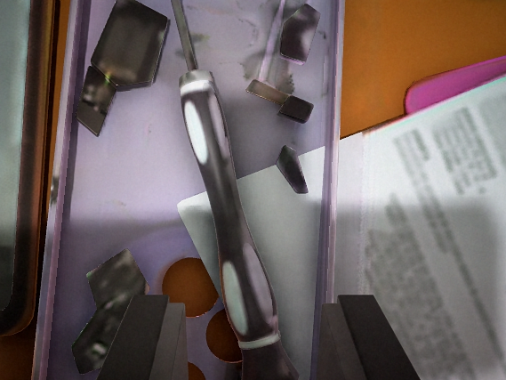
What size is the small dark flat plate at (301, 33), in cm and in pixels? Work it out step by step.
True size ≈ 2.1 cm
Edges: (289, 60), (306, 3)
Size in the image = sqrt((306 - 289)^2 + (60 - 3)^2) = 59 px
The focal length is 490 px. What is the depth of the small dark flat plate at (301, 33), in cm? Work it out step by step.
Depth = focal length * true size / size in the image = 490 * 2.1 / 59 = 17.4 cm
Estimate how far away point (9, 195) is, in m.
0.141
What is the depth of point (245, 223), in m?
0.147
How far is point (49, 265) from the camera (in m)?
0.133
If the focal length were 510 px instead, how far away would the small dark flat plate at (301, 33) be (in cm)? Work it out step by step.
Depth = focal length * true size / size in the image = 510 * 2.1 / 59 = 18.2 cm
